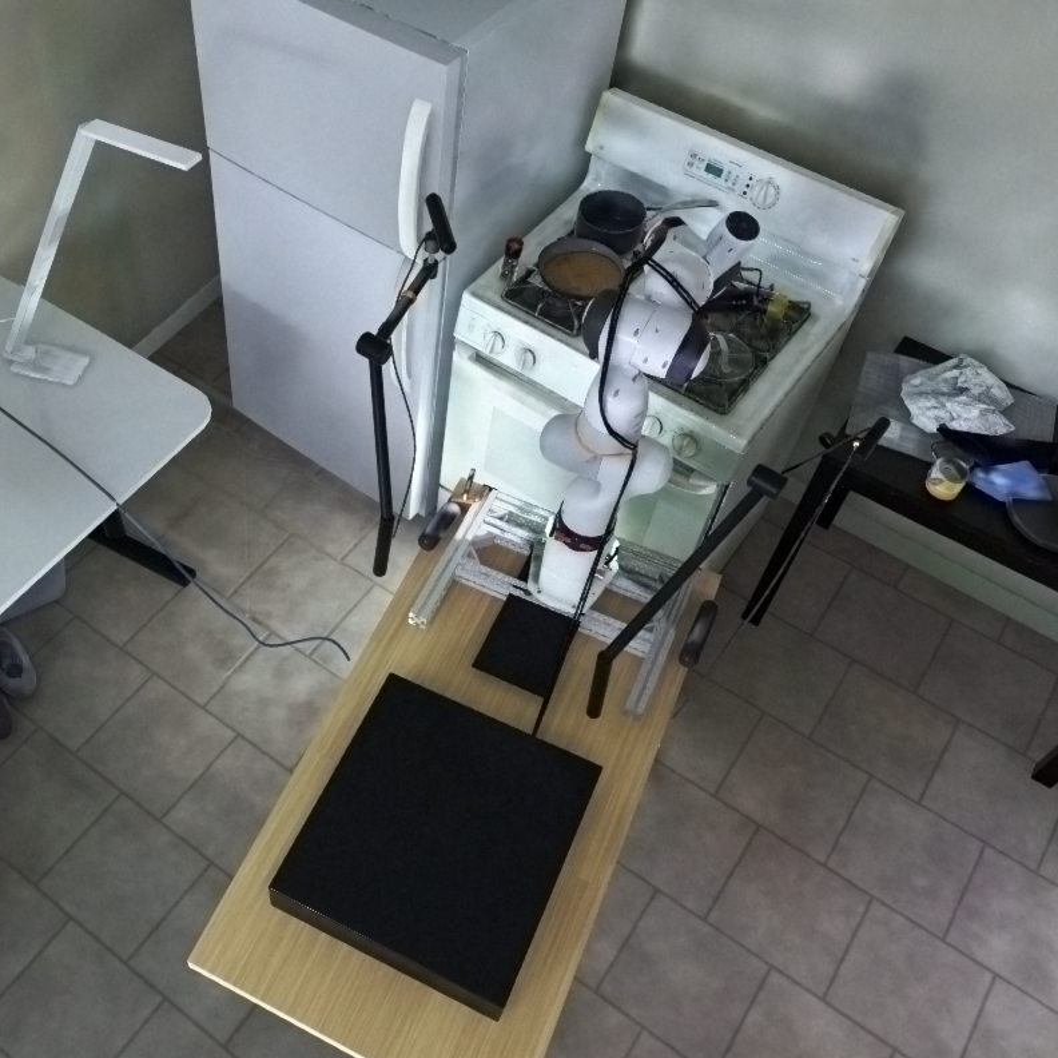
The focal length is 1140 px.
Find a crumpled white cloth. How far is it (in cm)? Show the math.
Position in the image: (931, 404)
Edges: (901, 391), (1012, 396)
Size in pixels = sqrt((1012 - 901)^2 + (396 - 391)^2) = 111 px
True size: about 27.2 cm
Distance = focal length * true size / size in pixels = 1140 * 27.2 / 111 = 279.4 cm
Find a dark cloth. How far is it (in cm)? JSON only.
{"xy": [1041, 458], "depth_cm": 267.5}
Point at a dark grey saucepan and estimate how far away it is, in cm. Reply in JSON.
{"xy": [623, 230], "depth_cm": 283.3}
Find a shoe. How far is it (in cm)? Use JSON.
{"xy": [8, 669], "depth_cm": 308.0}
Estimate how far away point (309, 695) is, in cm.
311.4
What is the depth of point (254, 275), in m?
3.09
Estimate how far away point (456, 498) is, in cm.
255.6
